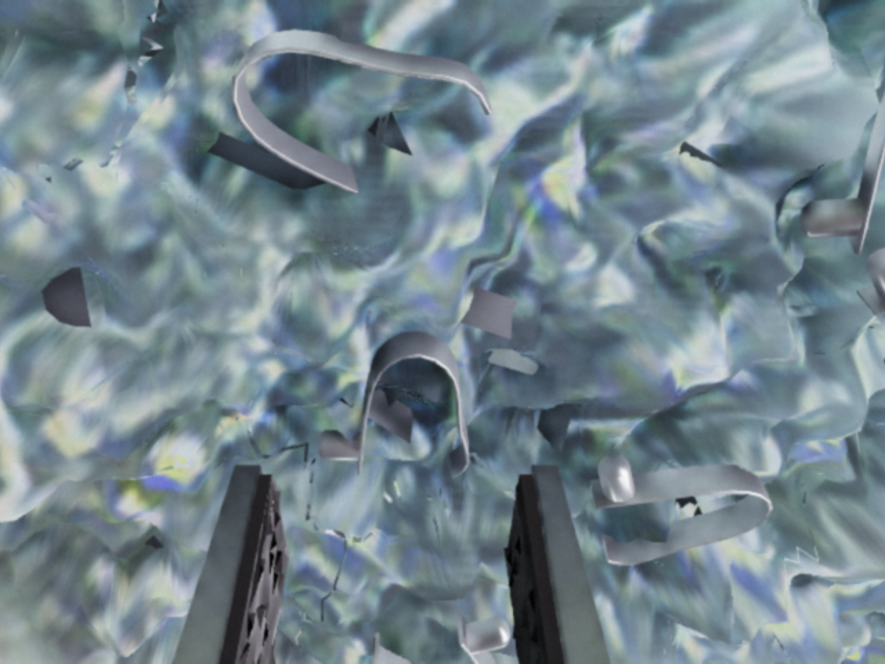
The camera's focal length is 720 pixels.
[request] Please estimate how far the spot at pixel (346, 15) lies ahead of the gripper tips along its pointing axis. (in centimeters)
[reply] Around 2.6 centimeters forward.
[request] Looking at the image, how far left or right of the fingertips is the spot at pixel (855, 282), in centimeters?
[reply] Just about 8.0 centimeters right.
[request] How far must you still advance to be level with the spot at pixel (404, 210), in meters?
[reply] Around 0.018 meters forward.
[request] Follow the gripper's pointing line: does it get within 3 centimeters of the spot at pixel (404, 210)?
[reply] No
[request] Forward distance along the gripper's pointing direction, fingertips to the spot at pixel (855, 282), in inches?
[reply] About 1.2 inches along the axis.
